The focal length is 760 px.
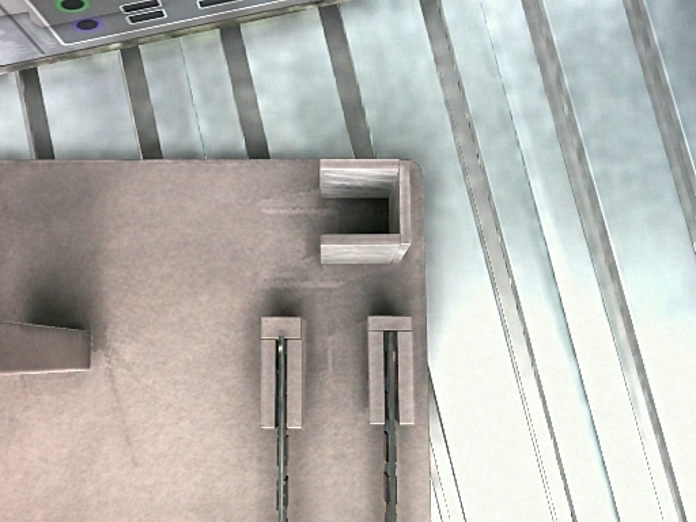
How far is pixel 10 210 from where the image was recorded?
0.280 meters

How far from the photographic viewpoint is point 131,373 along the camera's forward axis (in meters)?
0.275

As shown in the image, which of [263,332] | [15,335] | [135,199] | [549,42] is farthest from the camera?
[549,42]

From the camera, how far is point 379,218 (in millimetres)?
284

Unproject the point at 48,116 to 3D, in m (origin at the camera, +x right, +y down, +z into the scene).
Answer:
(-0.115, -0.056, 0.291)

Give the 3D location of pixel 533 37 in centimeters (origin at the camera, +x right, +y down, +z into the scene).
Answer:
(7.7, -9.3, 31.3)

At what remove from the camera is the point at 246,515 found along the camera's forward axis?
0.885 ft

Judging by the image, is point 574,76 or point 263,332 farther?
point 574,76

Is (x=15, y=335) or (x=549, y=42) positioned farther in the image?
(x=549, y=42)

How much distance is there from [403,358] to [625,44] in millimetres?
158

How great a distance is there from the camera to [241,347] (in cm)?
27.7

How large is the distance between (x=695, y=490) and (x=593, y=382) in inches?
2.12

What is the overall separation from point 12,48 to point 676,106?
0.253m

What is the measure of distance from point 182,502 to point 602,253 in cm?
18.7

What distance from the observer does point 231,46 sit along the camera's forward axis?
1.013ft

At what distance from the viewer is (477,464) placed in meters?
0.280

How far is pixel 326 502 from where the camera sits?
27.1 cm
